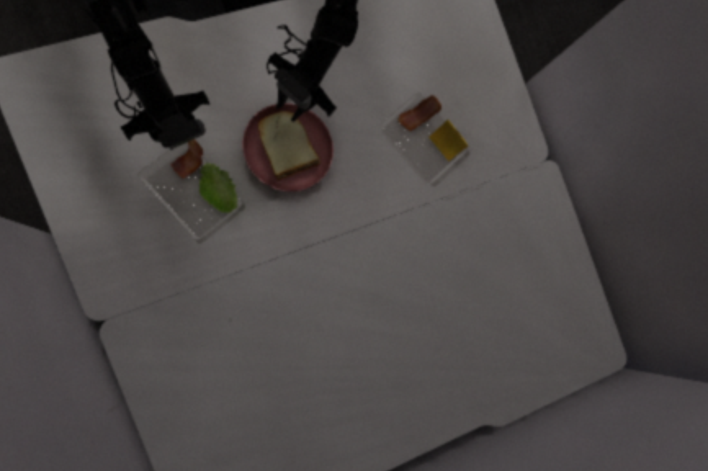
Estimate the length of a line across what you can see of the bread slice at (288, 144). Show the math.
True span ≈ 13.6 cm
Opposite edges: (275, 112), (298, 168)
Apparent span = sqrt((298 - 275)^2 + (168 - 112)^2) = 61 px
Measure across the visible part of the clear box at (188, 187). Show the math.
True span ≈ 20.4 cm
Opposite edges: (160, 155), (223, 226)
Apparent span = sqrt((223 - 160)^2 + (226 - 155)^2) = 95 px
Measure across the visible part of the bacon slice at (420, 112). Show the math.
True span ≈ 10.7 cm
Opposite edges: (402, 125), (438, 101)
Apparent span = sqrt((438 - 402)^2 + (125 - 101)^2) = 43 px
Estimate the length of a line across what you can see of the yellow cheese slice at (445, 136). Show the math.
True span ≈ 8.0 cm
Opposite edges: (438, 128), (458, 153)
Apparent span = sqrt((458 - 438)^2 + (153 - 128)^2) = 32 px
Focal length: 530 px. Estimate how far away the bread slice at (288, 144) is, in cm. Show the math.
Depth = focal length * true span / apparent span = 530 * 13.6 / 61 = 118.2 cm
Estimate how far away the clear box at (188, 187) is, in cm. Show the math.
Depth = focal length * true span / apparent span = 530 * 20.4 / 95 = 113.8 cm
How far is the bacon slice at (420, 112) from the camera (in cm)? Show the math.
Depth = focal length * true span / apparent span = 530 * 10.7 / 43 = 131.9 cm
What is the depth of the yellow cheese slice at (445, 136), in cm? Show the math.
Depth = focal length * true span / apparent span = 530 * 8.0 / 32 = 132.5 cm
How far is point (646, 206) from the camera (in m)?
1.185
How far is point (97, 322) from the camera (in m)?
1.213
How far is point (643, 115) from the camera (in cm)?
109.6
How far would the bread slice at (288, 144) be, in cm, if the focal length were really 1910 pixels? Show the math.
Depth = focal length * true span / apparent span = 1910 * 13.6 / 61 = 425.8 cm
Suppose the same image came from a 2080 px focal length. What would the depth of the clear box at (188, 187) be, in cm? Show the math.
Depth = focal length * true span / apparent span = 2080 * 20.4 / 95 = 446.7 cm
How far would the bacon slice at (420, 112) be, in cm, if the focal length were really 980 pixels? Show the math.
Depth = focal length * true span / apparent span = 980 * 10.7 / 43 = 243.9 cm
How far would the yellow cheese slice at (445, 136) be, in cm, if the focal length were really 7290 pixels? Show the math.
Depth = focal length * true span / apparent span = 7290 * 8.0 / 32 = 1822.5 cm
